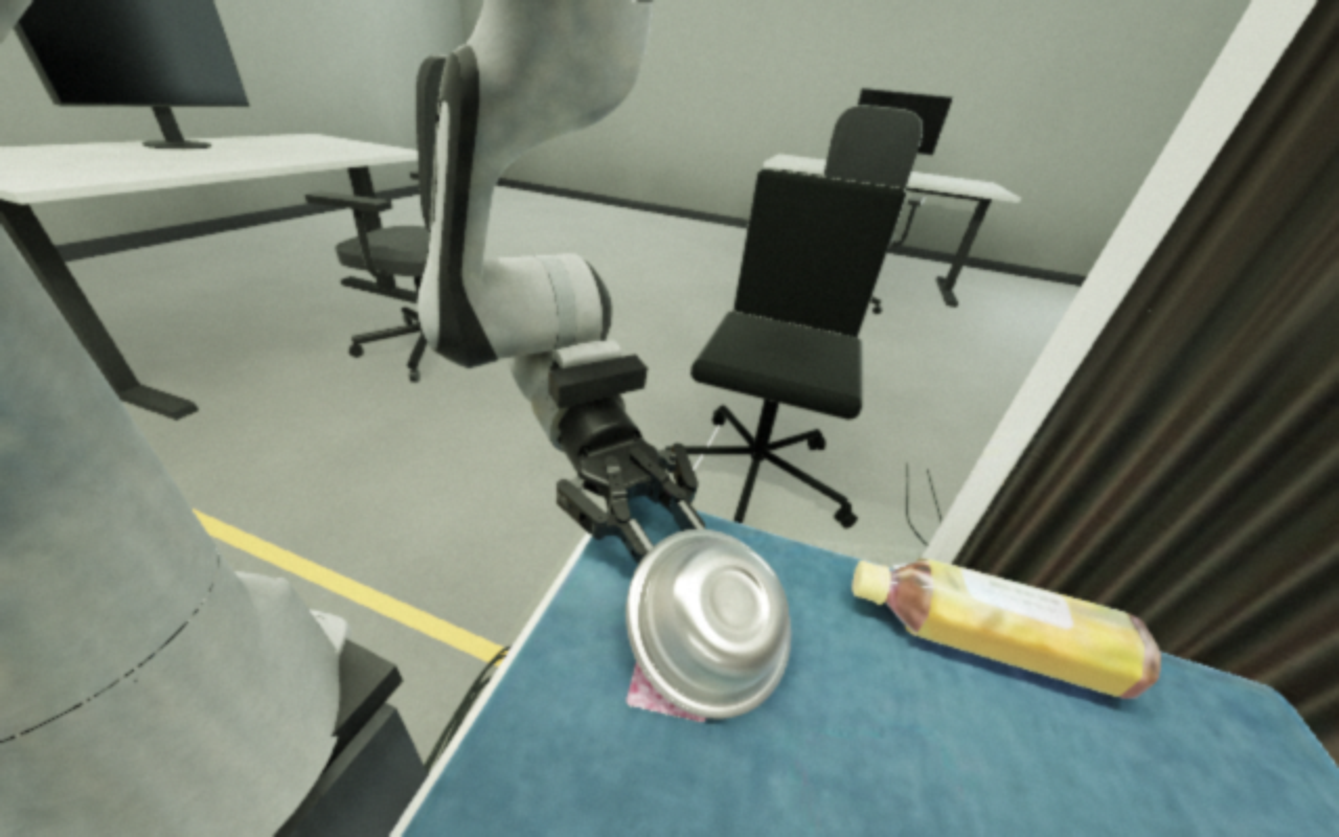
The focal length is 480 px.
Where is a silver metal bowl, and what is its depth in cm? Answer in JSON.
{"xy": [714, 607], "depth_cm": 33.1}
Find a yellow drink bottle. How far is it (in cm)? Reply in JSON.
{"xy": [1095, 630], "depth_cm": 35.3}
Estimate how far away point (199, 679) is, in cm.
21.3
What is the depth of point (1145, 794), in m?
0.321
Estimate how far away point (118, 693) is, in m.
0.185
